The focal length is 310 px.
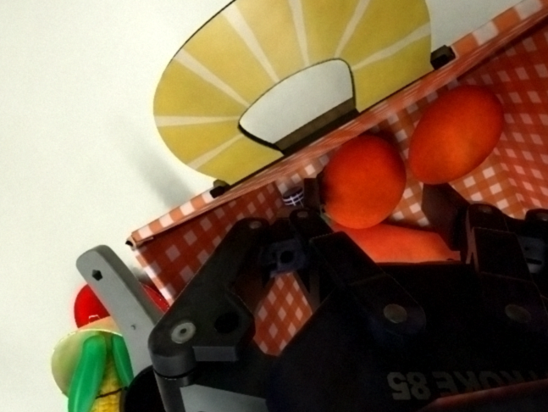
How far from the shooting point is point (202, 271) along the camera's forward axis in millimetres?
97

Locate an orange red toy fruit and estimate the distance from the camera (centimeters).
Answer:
[372,184], 14.3 centimeters

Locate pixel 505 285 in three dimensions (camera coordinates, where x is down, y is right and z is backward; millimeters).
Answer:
(18, 56, -73)

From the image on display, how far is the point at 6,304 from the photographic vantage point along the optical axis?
33.5 centimetres

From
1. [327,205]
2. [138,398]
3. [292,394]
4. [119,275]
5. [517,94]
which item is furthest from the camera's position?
[138,398]

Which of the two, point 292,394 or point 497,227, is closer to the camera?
point 292,394

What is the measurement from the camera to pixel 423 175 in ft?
0.423

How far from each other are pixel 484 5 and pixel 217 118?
0.156 m

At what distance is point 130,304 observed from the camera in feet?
0.617

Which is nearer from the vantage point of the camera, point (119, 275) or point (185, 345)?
point (185, 345)

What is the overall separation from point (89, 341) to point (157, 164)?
137 mm

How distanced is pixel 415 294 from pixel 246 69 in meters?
0.073

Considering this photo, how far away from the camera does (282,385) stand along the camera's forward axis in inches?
2.69

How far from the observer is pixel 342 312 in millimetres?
81

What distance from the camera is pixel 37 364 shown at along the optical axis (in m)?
0.362

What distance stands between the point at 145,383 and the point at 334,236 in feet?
0.606

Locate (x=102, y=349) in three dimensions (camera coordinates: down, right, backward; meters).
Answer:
(0.099, -0.120, -0.254)

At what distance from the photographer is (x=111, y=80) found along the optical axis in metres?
0.209
